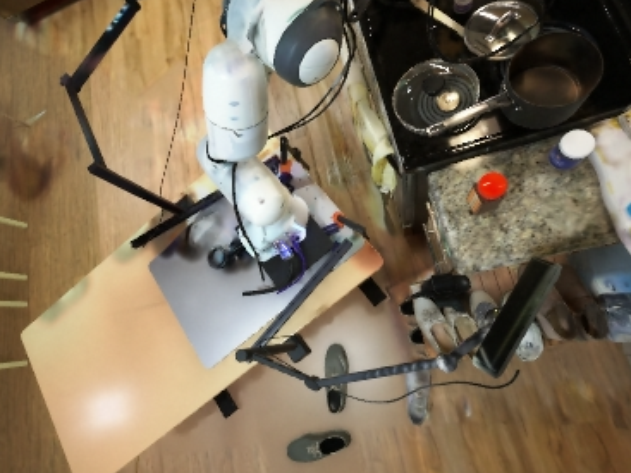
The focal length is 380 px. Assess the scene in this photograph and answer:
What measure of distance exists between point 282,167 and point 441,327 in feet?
2.490

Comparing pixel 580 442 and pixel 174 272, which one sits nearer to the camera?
pixel 174 272

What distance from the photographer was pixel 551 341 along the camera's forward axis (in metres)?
1.273

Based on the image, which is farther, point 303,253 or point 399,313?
point 399,313

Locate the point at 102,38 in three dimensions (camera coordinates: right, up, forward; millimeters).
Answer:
(-600, 555, 1010)

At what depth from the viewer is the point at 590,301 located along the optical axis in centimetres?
114.0

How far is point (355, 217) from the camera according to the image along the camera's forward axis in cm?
195.5

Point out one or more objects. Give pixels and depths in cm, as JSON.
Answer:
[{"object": "grey shoe", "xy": [318, 442], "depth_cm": 168.3}, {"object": "large dark grey saucepan", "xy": [547, 100], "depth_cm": 95.9}]

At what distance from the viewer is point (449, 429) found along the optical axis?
1.675 meters

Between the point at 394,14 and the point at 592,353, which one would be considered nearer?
the point at 394,14

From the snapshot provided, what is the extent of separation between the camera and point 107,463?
113.6 cm

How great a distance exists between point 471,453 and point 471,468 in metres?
0.059

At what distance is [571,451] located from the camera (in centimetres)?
157.4

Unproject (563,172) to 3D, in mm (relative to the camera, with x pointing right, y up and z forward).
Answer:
(599, 156, 984)

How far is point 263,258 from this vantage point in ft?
3.632

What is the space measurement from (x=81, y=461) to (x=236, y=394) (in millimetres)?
824

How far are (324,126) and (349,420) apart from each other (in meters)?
1.495

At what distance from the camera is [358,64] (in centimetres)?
120.4
